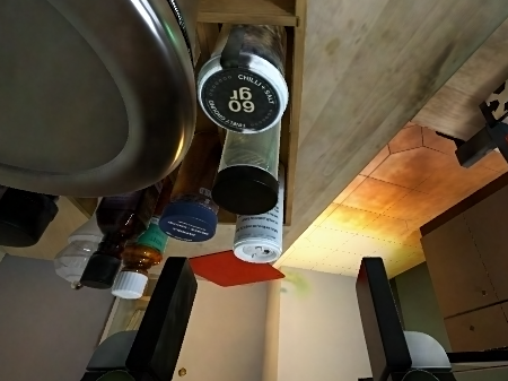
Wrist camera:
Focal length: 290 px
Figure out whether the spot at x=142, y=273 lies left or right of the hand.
left
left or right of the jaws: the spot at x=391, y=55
right
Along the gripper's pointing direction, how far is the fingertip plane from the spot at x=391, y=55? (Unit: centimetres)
18.8 cm
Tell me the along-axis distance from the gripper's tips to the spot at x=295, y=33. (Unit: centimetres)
12.8 cm
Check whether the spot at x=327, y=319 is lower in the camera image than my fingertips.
yes
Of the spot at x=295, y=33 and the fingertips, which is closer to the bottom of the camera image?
the fingertips
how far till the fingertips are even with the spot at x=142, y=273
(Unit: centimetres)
9.9 cm
